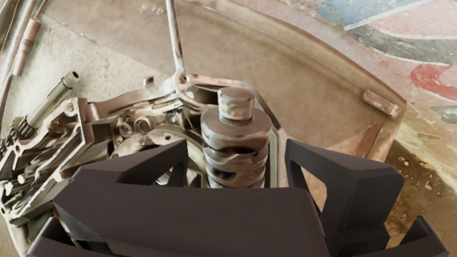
the long gear shaft at (65, 85) left or right of hand:
left
pre-approach end effector alignment for the deep socket at (20, 67) (centimeters; positive means right and down):
-31, -5
TCP move to point (277, 162) (L/R, U/D, F/B) (centimeters; use signs: + is right and down and forward):
+3, +2, +1
point (62, 128) left/right from fingers (centimeters; positive means right):
-15
forward distance from the jaw tips along the approach axis to the deep socket at (20, 67) (centimeters):
12
